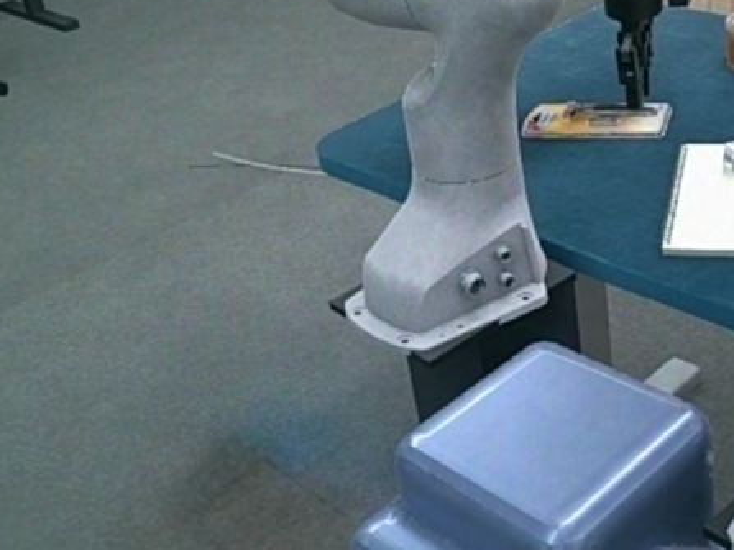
> Of the point at (682, 389) and the yellow razor package @ (575, 117), which sits deeper in the scene?
point at (682, 389)
> Between the yellow razor package @ (575, 117) and the point at (457, 13), what's the distance (m)? Just the number.
0.56
> Does the point at (486, 105) lie beyond 1.8m of the camera?
no
> From this vantage point, how far off is the point at (465, 82) (m)? Just the number.
1.01
